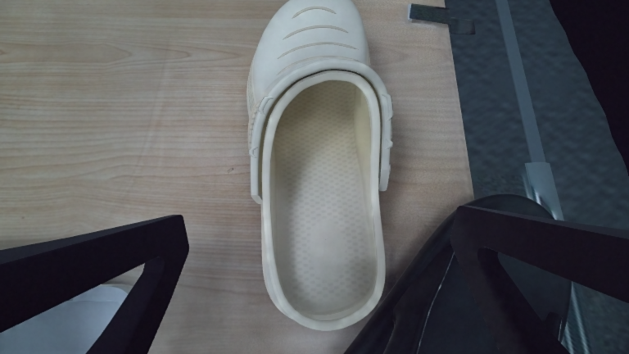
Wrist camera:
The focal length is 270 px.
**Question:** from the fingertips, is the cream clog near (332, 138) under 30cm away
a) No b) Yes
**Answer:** b)

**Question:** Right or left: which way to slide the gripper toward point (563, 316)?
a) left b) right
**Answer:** b)

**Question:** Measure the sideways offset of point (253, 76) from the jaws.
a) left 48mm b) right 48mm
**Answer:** a)

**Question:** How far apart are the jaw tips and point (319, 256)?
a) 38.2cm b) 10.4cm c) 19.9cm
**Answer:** b)

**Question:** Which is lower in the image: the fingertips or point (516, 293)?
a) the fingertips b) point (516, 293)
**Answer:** b)

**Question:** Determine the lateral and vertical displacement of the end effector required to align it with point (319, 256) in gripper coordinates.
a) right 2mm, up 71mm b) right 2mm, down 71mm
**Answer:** b)

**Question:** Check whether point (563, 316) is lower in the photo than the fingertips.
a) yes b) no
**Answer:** a)

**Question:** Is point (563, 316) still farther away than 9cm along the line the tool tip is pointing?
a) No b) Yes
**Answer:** a)

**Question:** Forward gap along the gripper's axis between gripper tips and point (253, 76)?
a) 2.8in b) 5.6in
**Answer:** b)

